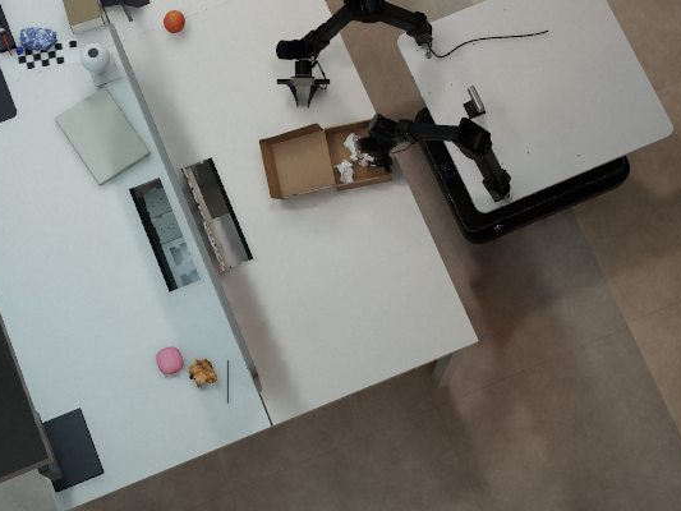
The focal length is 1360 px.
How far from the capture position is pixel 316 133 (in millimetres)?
4445

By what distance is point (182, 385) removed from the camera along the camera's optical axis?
4.27 m

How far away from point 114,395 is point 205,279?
0.47 m

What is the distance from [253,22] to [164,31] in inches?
11.95

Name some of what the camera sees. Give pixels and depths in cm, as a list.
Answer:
- white vase (99, 58): 442.2 cm
- brown cardboard box (288, 171): 443.6 cm
- flat rectangular slab (114, 137): 446.4 cm
- blue packet (40, 35): 453.7 cm
- checkerboard pattern sheet (70, 54): 456.5 cm

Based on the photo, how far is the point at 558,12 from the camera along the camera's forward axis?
4.63 m

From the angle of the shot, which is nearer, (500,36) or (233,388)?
(233,388)

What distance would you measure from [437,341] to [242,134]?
37.05 inches

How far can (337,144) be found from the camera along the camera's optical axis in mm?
4490

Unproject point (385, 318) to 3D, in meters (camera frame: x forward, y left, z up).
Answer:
(4.339, -0.143, -0.202)

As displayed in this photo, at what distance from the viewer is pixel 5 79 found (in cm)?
454.0

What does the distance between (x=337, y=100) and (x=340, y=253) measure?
1.739ft

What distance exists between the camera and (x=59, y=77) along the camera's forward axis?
454.4 centimetres

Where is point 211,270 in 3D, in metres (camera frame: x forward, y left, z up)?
(4.018, 0.381, -0.043)

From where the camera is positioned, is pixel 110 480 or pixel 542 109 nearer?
pixel 110 480

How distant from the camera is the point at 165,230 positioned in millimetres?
4502

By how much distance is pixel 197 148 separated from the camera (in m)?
4.48
